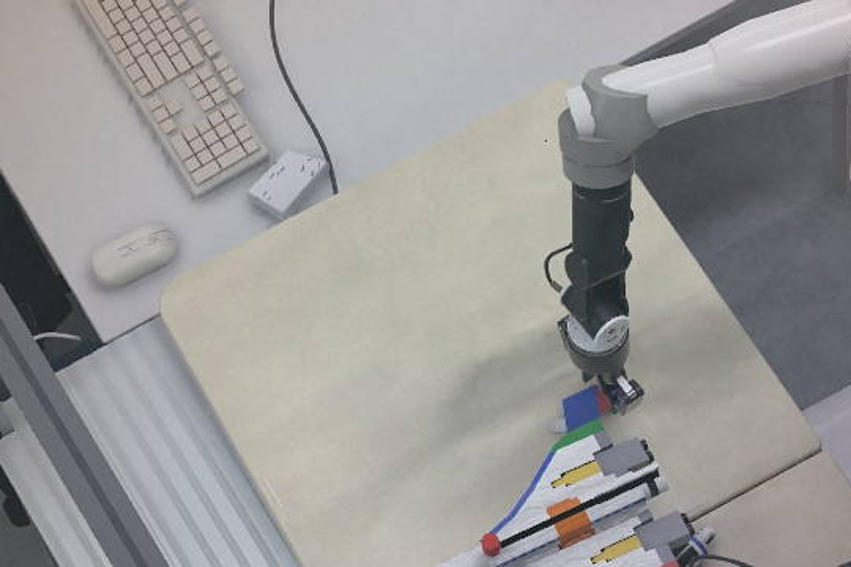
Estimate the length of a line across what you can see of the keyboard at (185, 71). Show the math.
True span ≈ 13.2 cm
Endpoints: (135, 103), (220, 50)
Span in the image = √((220 - 135)² + (103 - 50)²) = 100 px
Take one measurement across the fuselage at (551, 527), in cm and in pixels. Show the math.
True span ≈ 5.0 cm
Endpoints: (544, 511), (561, 549)
Span in the image = √((561 - 544)² + (549 - 511)²) = 42 px
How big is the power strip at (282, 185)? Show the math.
True span ≈ 9.0 cm
Endpoints: (263, 207), (308, 156)
Span in the image = √((308 - 263)² + (207 - 156)²) = 68 px
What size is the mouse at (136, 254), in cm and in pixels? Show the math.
True span ≈ 11.3 cm
Endpoints: (94, 275), (173, 236)
Span in the image = √((173 - 94)² + (275 - 236)²) = 88 px
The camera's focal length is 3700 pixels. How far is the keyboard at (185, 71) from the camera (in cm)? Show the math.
Distance = focal length · true span / span in the image = 3700 · 13.2 / 100 = 488.4 cm
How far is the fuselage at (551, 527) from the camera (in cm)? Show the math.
Distance = focal length · true span / span in the image = 3700 · 5.0 / 42 = 440.5 cm
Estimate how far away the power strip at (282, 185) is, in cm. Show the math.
Distance = focal length · true span / span in the image = 3700 · 9.0 / 68 = 489.7 cm
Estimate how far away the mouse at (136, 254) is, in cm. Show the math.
Distance = focal length · true span / span in the image = 3700 · 11.3 / 88 = 475.1 cm
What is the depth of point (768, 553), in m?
4.40
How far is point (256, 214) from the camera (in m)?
4.81
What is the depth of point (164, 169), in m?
4.85
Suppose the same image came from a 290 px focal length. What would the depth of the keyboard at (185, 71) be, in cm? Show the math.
Distance = focal length · true span / span in the image = 290 · 13.2 / 100 = 38.3 cm
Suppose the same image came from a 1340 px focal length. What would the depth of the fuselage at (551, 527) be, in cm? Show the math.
Distance = focal length · true span / span in the image = 1340 · 5.0 / 42 = 159.5 cm
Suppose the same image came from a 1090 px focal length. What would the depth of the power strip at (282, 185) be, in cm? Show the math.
Distance = focal length · true span / span in the image = 1090 · 9.0 / 68 = 144.3 cm
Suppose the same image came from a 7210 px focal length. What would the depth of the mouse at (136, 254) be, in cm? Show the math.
Distance = focal length · true span / span in the image = 7210 · 11.3 / 88 = 925.8 cm
